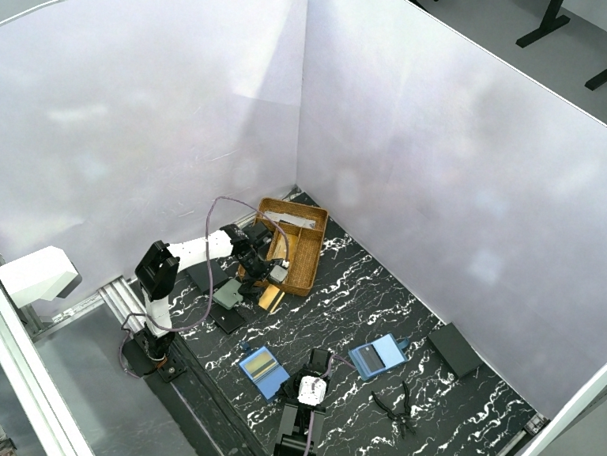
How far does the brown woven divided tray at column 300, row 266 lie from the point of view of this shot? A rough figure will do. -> 2.0 metres
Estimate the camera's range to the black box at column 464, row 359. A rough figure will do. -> 1.8 metres
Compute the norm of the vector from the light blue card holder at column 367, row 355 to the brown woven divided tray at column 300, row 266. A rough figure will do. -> 0.4 metres
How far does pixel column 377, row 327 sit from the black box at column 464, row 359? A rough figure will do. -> 0.3 metres
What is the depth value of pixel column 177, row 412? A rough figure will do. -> 1.6 metres
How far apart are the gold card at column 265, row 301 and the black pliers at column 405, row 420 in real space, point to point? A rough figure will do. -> 0.5 metres
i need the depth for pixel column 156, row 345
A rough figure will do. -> 1.6 metres
